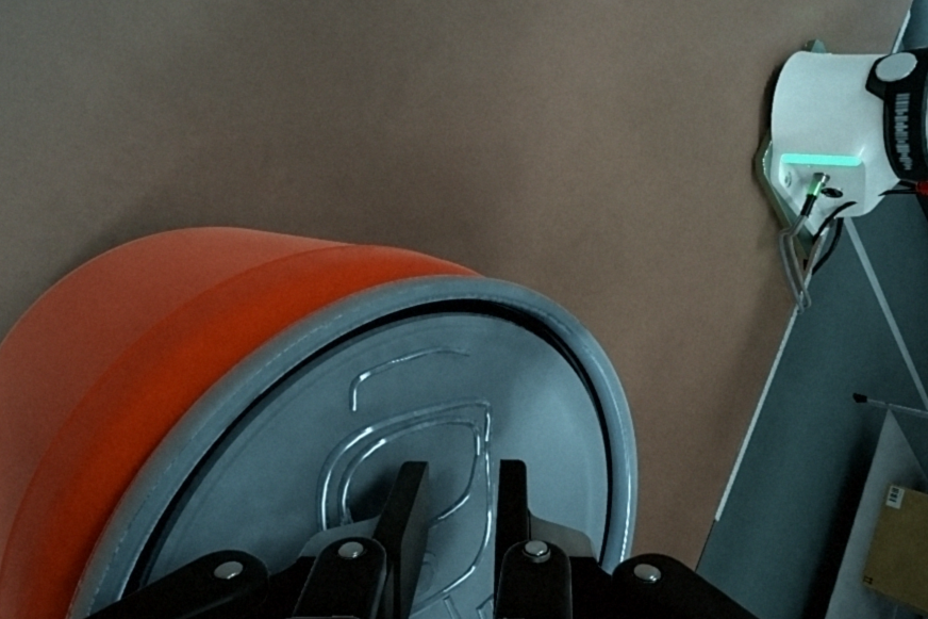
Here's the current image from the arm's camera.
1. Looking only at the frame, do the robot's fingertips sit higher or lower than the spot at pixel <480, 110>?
In the frame, the robot's fingertips appear lower than the spot at pixel <480, 110>.
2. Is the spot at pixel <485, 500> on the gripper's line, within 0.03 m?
yep
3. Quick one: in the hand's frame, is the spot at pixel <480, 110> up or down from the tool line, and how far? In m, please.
Go 0.125 m up.
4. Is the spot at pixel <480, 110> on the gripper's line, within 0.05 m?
nope
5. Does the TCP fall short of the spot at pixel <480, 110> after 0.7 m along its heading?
nope
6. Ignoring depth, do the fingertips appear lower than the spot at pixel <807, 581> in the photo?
Nope.
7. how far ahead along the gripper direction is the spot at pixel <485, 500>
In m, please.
Something like 0.024 m.
